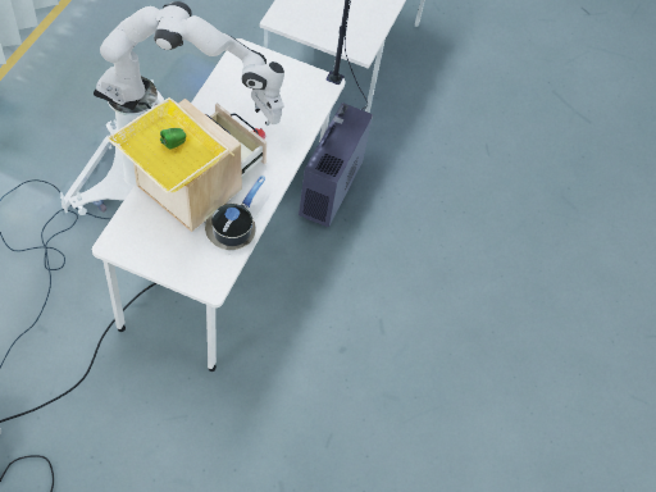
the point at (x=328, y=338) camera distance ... 4.58m
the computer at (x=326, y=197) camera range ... 4.71m
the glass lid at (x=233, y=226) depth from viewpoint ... 3.85m
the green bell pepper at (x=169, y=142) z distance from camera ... 3.70m
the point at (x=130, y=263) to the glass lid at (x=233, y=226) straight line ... 0.46m
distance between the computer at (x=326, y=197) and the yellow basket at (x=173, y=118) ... 1.12m
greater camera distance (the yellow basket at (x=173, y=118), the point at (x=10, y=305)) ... The point at (x=10, y=305)
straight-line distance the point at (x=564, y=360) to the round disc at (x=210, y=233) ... 1.94m
